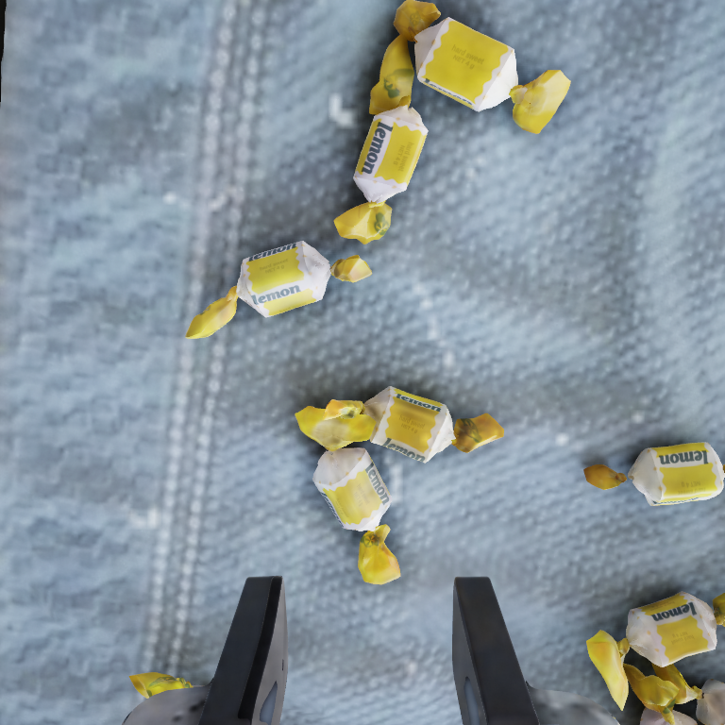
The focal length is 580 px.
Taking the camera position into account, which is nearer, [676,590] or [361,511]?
[361,511]

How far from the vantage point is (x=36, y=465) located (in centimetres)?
17.4

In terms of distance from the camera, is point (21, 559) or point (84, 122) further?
point (21, 559)

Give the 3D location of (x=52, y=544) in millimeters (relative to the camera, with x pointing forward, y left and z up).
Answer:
(180, 96, -56)

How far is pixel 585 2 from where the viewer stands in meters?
0.149

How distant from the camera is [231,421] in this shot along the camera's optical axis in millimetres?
173

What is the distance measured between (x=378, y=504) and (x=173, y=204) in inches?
3.98

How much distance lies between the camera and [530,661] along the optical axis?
0.622 feet

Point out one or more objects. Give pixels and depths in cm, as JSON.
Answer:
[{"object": "sweet", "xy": [395, 159], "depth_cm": 14.6}]

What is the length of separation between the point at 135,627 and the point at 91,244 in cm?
12.3

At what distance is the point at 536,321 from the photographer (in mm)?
166

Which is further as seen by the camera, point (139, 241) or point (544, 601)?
point (544, 601)

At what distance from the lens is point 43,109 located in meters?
0.152

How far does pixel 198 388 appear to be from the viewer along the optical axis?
0.172m

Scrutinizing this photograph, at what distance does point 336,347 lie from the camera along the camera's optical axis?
6.62 inches

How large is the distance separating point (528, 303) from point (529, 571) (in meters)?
0.085

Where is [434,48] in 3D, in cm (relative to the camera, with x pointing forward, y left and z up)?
(13.9, -1.7, 7.5)

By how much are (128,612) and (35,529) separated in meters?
0.040
